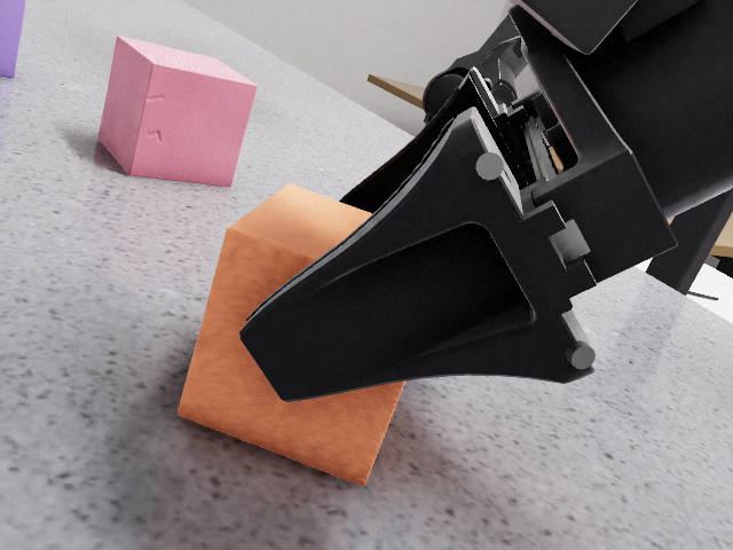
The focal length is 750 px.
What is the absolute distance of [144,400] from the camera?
0.219 m

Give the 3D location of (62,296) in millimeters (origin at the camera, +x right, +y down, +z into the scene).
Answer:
(-106, 7, 259)

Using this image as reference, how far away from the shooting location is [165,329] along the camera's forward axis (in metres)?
0.261

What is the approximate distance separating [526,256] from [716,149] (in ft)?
0.222

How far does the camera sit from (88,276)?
27.8cm

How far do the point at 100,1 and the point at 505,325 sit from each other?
1.024m

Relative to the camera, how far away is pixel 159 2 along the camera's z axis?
1241mm

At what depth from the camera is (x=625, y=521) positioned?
0.240 m

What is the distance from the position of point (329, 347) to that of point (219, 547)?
5.5 cm

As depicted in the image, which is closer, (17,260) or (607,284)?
(17,260)

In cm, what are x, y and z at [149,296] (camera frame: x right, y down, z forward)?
(-8.1, 0.8, 27.9)

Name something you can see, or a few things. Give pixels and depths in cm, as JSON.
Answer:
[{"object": "pink block", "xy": [180, 115], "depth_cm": 39.5}]

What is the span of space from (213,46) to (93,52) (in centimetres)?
30.3

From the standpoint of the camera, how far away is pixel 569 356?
0.454 ft

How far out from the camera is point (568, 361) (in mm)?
141

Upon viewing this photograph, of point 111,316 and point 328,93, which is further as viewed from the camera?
point 328,93

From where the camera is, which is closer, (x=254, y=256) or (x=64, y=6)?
(x=254, y=256)

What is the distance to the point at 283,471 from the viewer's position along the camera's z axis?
0.209 m
